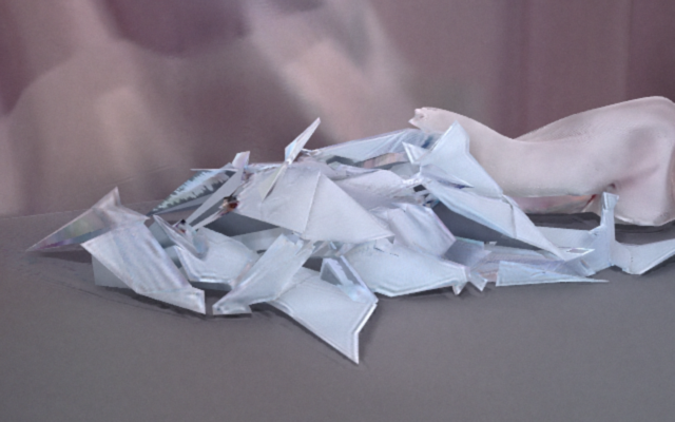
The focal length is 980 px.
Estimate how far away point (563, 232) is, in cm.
49.3
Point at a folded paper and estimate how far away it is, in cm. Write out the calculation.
Pixel: (336, 317)
Endpoints: (246, 273), (370, 315)
Apparent size = √((370 - 246)² + (315 - 273)²) = 131 px
Physical size ≈ 5.9 cm
Depth = focal length × physical size / apparent size = 980 × 5.9 / 131 = 44.1 cm
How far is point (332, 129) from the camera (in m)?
0.754
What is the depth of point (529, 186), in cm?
52.0
